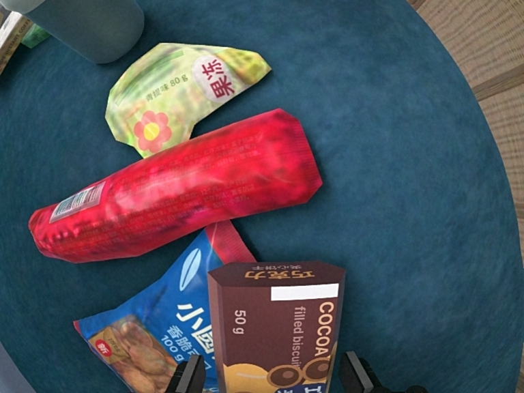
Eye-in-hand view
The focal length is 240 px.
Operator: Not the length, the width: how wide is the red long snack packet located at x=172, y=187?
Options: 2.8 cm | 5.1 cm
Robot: 5.1 cm
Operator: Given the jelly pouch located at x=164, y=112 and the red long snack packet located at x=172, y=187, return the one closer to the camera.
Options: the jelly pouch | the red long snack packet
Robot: the red long snack packet
